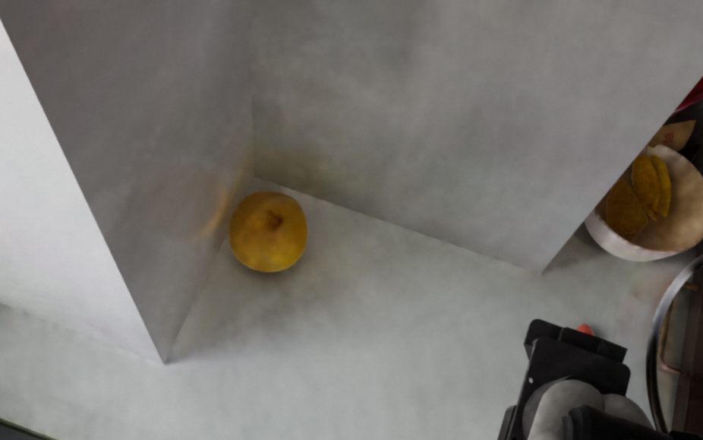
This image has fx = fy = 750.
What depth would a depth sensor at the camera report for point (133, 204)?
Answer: 486 mm
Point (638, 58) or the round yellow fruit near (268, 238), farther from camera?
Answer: the round yellow fruit near (268, 238)
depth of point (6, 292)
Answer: 670 mm
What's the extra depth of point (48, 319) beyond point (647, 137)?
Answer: 158 mm
